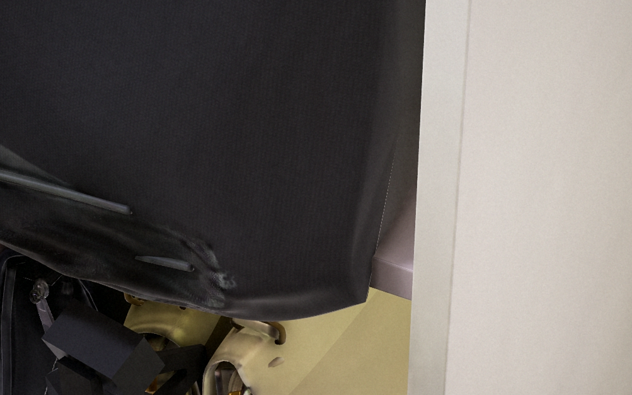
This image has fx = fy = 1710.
What distance is the spot at pixel column 130, row 175 from the camera at?
A. 103.0 cm
B. 57.3 cm
=> B. 57.3 cm
How far away does the spot at pixel column 358, row 235 sit from the point where this was shot?
A. 124.0 cm
B. 59.2 cm
=> B. 59.2 cm
Is the distance from the camera to the spot at pixel column 157, row 38 smaller than the distance from the camera to the spot at pixel column 159, row 319?
A. No
B. Yes
=> B. Yes
From this vantage point, how far off is the spot at pixel column 337, row 227?
A. 105.3 cm
B. 189.9 cm
C. 58.4 cm
=> C. 58.4 cm
In the actual world, the spot at pixel column 303, row 217 is how far from the spot at pixel column 130, row 175?
A. 6.0 cm
B. 9.7 cm
=> A. 6.0 cm
